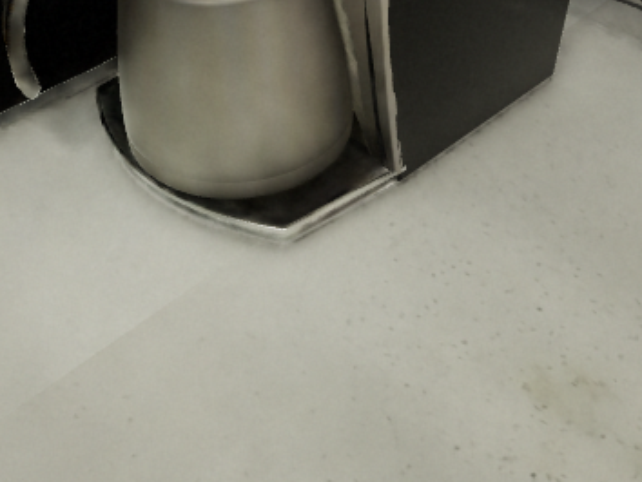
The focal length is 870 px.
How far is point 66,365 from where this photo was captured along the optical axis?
1.509ft

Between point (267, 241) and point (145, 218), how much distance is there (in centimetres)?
8.0

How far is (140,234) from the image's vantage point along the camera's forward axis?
528mm

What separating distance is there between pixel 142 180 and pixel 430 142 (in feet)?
0.60

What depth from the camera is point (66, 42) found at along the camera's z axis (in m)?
0.59

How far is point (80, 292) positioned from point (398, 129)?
209 millimetres

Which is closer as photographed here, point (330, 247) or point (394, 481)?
point (394, 481)

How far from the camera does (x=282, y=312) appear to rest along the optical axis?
1.592ft

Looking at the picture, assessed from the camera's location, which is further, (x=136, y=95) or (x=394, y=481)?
(x=136, y=95)

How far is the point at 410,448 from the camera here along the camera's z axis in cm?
42.7

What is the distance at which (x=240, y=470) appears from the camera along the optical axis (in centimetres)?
41.8

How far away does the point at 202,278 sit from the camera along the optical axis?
1.651 feet

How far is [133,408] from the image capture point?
17.37 inches

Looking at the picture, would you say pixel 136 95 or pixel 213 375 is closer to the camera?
pixel 213 375

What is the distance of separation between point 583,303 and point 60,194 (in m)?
0.32

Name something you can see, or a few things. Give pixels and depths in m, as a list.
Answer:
- coffee carafe (252, 48): 0.466 m

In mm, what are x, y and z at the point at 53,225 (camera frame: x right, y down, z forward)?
(-169, -10, 534)

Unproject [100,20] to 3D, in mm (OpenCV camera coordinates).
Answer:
(-155, -155, 596)
